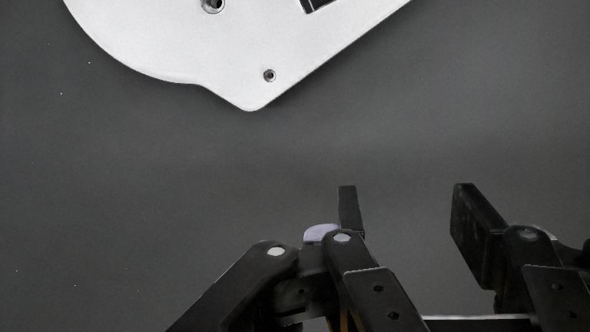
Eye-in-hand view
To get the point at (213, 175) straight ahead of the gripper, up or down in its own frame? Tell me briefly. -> Shift down.
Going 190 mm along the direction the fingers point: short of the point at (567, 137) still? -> no
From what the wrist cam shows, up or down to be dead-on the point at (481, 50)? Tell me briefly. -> I'd say up.
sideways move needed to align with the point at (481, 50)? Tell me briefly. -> Probably 54 mm right.
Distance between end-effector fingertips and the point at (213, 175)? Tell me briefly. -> It's 135 mm.
